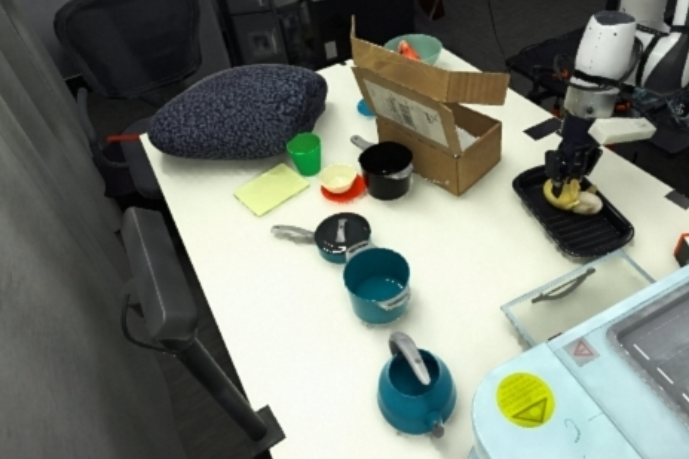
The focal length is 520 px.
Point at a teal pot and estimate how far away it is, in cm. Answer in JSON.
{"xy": [379, 303], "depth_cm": 83.2}
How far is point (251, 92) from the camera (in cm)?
118.4
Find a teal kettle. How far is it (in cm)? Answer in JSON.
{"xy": [426, 406], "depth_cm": 72.2}
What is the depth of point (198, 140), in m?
1.18
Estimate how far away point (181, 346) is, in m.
0.56
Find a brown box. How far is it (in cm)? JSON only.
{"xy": [429, 116], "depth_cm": 98.9}
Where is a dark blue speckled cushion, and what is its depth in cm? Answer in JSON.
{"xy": [248, 100], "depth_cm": 117.5}
